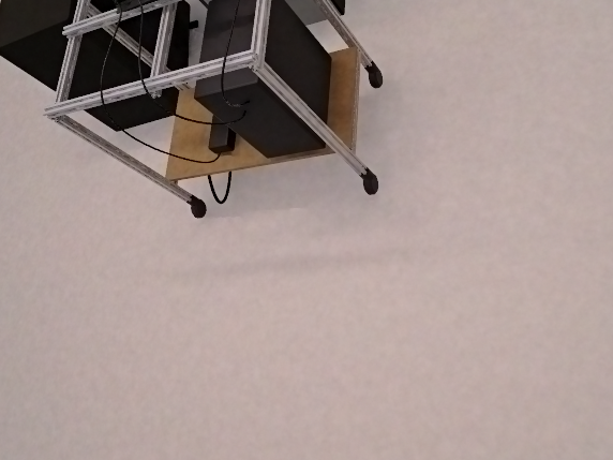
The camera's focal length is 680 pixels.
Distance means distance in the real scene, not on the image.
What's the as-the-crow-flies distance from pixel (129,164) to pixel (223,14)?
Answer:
Somewhere around 0.46 m.
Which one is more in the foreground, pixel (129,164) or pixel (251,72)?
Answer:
Pixel (251,72), it seems.
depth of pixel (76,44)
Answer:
1.54 m.
